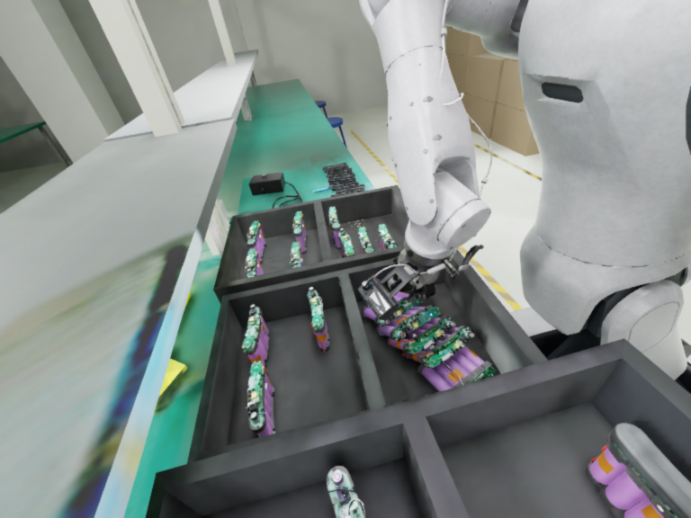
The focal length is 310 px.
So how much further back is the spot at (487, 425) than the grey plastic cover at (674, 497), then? 5.0 inches
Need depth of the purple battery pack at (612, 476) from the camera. 12.7 inches
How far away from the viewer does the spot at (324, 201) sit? 40.0 inches
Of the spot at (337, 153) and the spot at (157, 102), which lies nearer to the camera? the spot at (157, 102)
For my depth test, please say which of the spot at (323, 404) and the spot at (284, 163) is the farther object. the spot at (284, 163)
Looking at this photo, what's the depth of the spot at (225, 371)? 23.4 inches
